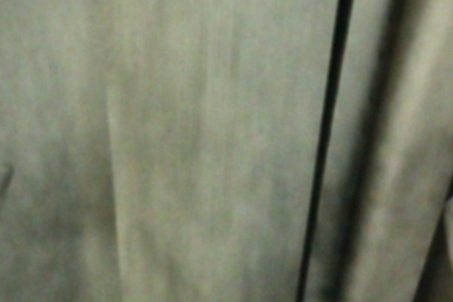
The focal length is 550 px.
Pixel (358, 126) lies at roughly 0.212 metres from the camera.
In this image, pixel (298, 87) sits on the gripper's right.
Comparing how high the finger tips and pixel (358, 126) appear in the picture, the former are lower.
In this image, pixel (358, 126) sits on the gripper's right.
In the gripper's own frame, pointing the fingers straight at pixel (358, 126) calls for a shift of 0.058 metres right and 0.026 metres down.
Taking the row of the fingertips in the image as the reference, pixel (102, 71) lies above it.
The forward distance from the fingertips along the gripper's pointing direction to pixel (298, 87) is 0.011 metres.
